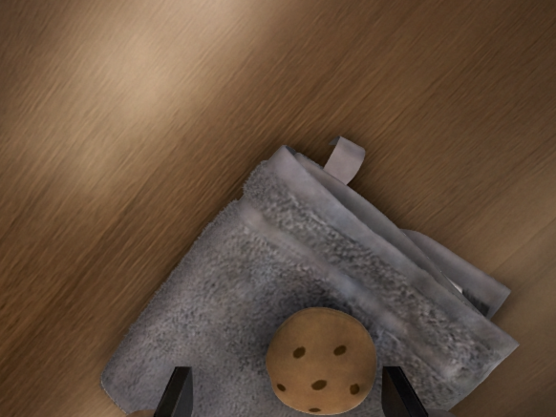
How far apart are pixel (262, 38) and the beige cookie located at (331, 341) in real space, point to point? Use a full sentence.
Measured in 3D, the distance from pixel (262, 38) to the beige cookie located at (331, 341) is 146 mm.
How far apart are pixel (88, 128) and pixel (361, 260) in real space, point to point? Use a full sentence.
Measured in 3D, the distance from pixel (88, 128) to pixel (361, 260) is 155 mm.
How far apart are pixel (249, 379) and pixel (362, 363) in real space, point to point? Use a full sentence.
Measured in 3D, the distance from pixel (249, 379) to pixel (362, 363) is 70 mm.
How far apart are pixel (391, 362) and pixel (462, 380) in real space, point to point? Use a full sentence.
Measured in 3D, the distance from pixel (391, 362) to pixel (462, 380) is 40 mm.
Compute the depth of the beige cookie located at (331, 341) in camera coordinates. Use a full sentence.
Relative to the camera, the beige cookie located at (331, 341) sits at a depth of 180 mm.
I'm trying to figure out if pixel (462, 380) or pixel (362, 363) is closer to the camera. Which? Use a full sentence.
Between pixel (462, 380) and pixel (362, 363), the lens is nearest to pixel (362, 363).
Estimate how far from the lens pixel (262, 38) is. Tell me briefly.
Pixel (262, 38) appears at a camera distance of 186 mm.
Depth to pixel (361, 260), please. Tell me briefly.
Measured from the camera, pixel (361, 260) is 198 mm away.
